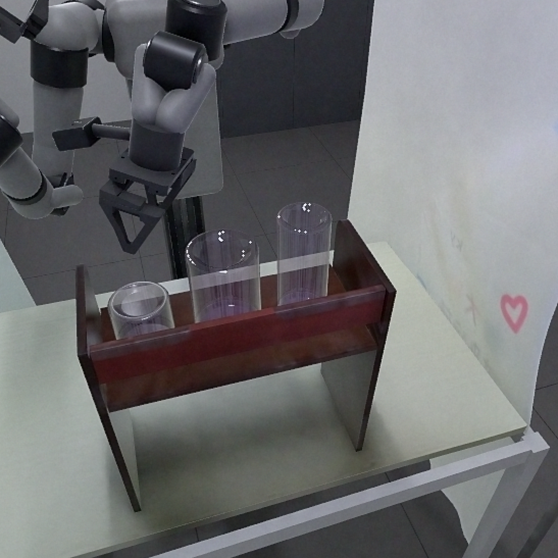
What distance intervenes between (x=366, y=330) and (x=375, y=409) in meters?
0.293

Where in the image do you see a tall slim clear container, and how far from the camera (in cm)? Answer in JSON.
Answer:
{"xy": [305, 220], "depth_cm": 71.7}

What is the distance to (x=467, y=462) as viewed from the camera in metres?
0.969

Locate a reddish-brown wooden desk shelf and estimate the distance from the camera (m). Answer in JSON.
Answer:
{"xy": [356, 356], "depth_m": 0.877}

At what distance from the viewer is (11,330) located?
1191 mm

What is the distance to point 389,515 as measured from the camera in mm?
1639

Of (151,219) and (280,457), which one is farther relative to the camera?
(280,457)

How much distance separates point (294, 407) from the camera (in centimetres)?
103.7

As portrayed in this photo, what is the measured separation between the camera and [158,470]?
940mm

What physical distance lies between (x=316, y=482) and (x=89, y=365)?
462mm

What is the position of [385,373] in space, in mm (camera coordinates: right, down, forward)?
(210, 188, 1098)

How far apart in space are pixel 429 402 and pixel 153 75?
0.768 metres

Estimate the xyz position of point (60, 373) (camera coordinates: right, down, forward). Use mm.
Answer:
(-429, 187, 1100)

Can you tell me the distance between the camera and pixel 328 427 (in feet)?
3.291

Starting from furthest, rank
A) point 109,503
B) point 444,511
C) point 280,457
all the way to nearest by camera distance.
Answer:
point 444,511 > point 280,457 > point 109,503

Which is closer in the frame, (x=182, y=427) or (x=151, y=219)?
(x=151, y=219)

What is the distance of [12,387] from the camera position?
1.075 m

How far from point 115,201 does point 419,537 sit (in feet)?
4.663

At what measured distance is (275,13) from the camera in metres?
0.683
